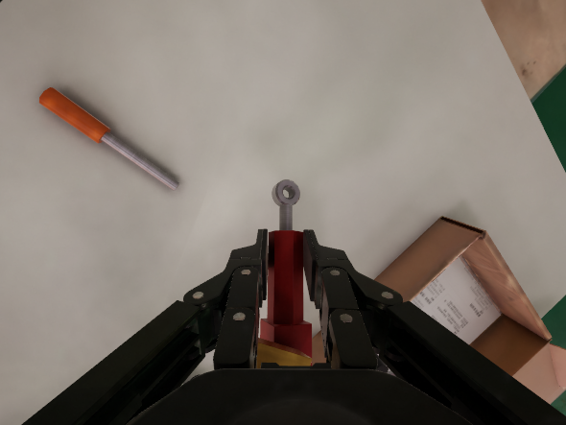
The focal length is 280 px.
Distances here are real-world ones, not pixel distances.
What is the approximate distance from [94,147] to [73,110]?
0.091ft

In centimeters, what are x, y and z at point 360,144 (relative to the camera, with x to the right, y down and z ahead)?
(6.9, -6.1, 25.5)

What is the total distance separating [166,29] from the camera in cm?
20.0

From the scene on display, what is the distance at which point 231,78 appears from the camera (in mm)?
217

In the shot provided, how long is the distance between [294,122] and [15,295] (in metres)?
0.26

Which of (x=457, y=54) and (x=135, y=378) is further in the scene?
(x=457, y=54)

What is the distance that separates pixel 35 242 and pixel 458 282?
0.40 meters

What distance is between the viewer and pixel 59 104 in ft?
0.60

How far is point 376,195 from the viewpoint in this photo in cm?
27.1

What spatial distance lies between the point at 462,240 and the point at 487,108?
132mm

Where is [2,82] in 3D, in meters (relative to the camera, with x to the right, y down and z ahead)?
(-0.186, -0.086, 0.185)

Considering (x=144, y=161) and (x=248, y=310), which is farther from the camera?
(x=144, y=161)

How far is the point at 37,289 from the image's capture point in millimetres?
219

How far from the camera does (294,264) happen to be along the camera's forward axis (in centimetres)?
15.2

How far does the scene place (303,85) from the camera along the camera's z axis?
9.11 inches

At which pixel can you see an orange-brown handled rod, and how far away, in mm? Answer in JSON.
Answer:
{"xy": [102, 133], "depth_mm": 194}

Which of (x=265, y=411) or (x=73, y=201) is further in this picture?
(x=73, y=201)

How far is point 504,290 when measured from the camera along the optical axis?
0.29 m
